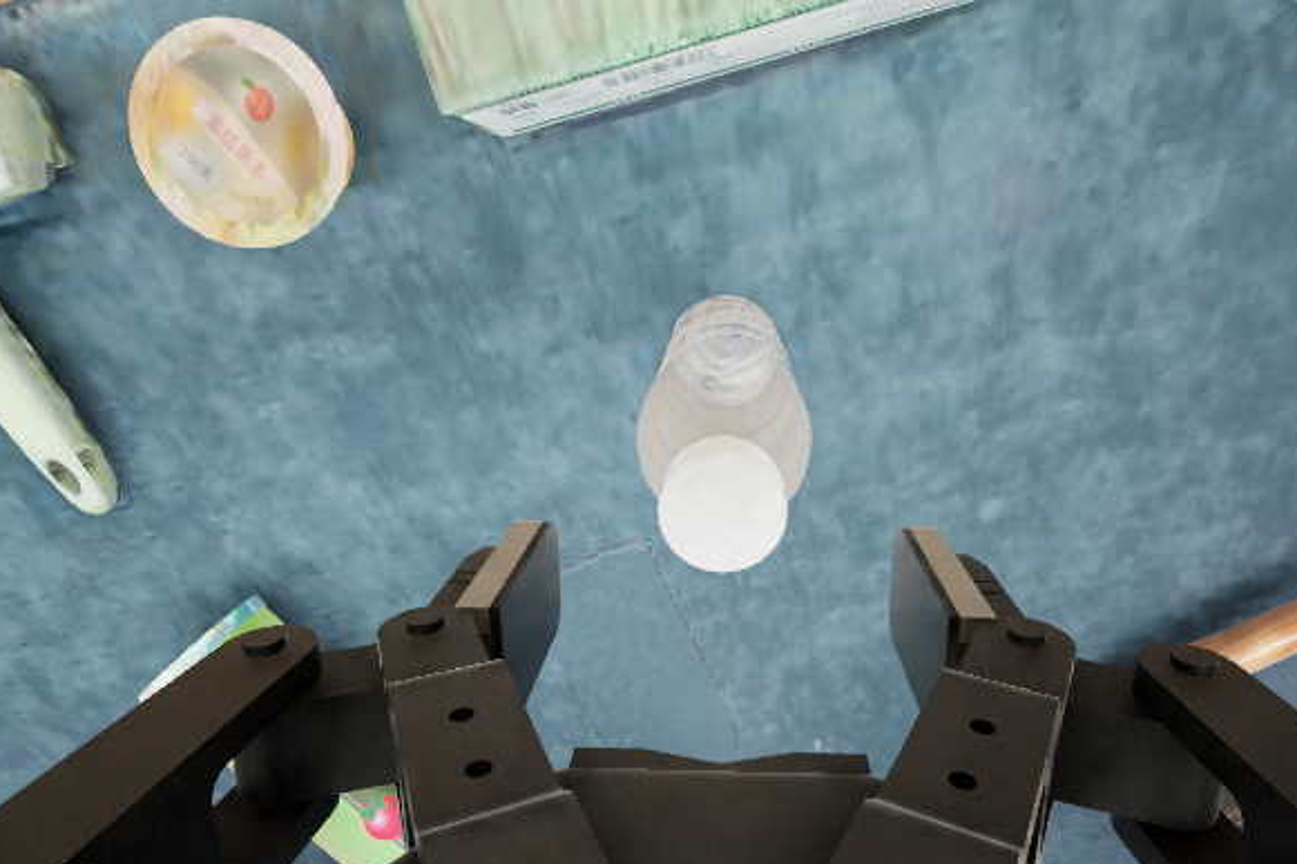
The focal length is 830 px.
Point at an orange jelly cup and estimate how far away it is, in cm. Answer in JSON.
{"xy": [280, 150], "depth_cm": 35.0}
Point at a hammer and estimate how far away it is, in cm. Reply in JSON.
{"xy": [1257, 653], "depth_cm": 42.0}
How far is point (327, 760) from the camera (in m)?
0.104
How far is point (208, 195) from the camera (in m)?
0.356
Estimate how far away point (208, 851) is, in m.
0.087
